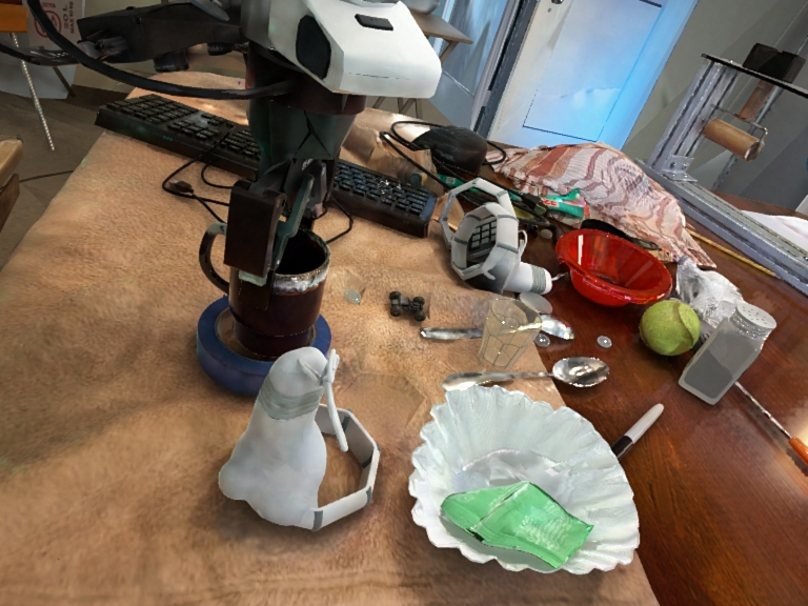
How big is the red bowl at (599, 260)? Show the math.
True span: about 14.3 cm
Edges: (556, 246), (665, 296)
Apparent span = sqrt((665 - 556)^2 + (296 - 246)^2) = 120 px
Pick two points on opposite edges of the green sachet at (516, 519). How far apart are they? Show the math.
True span: about 7.6 cm
Edges: (473, 489), (570, 556)
Apparent span = sqrt((570 - 473)^2 + (556 - 489)^2) = 118 px
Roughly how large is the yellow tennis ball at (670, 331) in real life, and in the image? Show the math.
True span: about 6.2 cm
Edges: (670, 300), (670, 355)
Apparent span = 355 - 300 = 55 px
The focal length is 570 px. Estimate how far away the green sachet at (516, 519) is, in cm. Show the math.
Distance = focal length * true span / apparent span = 570 * 7.6 / 118 = 36.7 cm
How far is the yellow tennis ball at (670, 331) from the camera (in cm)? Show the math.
Distance = focal length * true span / apparent span = 570 * 6.2 / 55 = 64.3 cm
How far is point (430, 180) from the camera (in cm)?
83.6
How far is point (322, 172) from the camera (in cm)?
39.7
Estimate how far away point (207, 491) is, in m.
0.364
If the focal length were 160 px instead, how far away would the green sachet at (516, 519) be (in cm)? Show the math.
Distance = focal length * true span / apparent span = 160 * 7.6 / 118 = 10.3 cm
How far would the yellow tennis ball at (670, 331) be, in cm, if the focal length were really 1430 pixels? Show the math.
Distance = focal length * true span / apparent span = 1430 * 6.2 / 55 = 161.2 cm
